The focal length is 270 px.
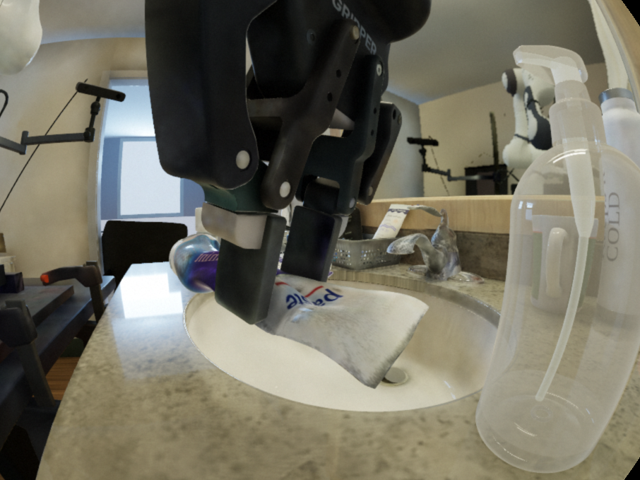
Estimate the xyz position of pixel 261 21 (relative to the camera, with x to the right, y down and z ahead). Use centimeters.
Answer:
(-1.6, -6.3, 6.1)

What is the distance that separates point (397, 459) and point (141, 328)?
9.38 inches

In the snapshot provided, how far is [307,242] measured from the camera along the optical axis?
119 mm

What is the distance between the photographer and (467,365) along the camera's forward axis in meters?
0.307

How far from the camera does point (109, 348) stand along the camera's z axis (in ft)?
0.540

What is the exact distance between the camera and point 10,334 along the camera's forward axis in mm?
91

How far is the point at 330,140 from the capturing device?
107 millimetres

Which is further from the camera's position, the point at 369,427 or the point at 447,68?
the point at 447,68

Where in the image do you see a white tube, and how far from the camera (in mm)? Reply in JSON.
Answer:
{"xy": [394, 219], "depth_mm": 557}

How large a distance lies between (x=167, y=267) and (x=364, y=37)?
0.570 meters

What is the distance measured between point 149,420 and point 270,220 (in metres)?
0.125

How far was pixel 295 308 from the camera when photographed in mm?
86

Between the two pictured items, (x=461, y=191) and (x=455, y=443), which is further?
(x=461, y=191)

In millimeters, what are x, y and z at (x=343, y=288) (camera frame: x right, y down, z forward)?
(10, 20, 111)

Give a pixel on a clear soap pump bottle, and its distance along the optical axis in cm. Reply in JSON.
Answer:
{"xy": [530, 384], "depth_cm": 7.0}

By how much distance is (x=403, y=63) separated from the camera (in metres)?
0.544

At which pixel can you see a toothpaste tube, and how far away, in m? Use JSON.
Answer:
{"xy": [376, 329], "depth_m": 0.072}

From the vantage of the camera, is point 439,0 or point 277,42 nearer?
point 277,42

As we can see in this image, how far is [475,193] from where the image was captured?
443 mm

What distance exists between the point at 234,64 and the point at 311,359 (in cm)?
46.1
